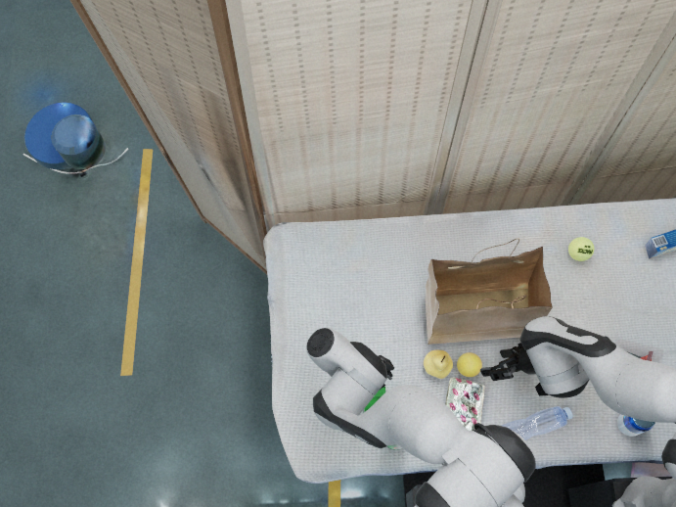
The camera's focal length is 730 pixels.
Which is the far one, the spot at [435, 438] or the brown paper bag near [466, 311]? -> the brown paper bag near [466, 311]
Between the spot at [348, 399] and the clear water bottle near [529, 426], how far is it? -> about 0.61 meters
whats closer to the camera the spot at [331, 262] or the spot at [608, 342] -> the spot at [608, 342]
